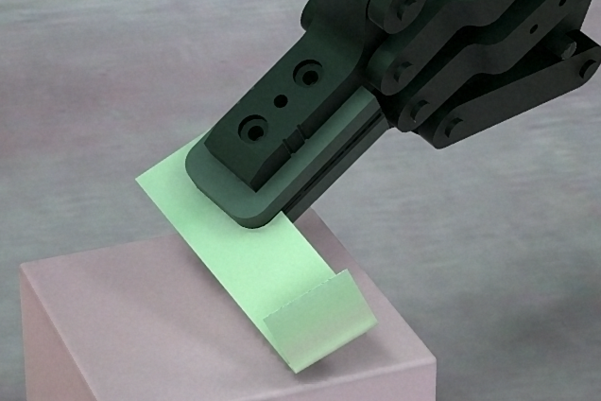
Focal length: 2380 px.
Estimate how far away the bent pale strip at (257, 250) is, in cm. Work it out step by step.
True span ~ 1.9 cm
Edge pixels: (220, 281), (291, 222)
Span in pixels = sqrt((291 - 220)**2 + (281 - 222)**2) = 92 px
Distance = focal length * true span / span in pixels = 2380 * 1.9 / 92 = 49.2 cm
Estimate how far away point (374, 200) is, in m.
0.68
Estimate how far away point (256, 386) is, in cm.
47.3
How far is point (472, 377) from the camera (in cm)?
59.8
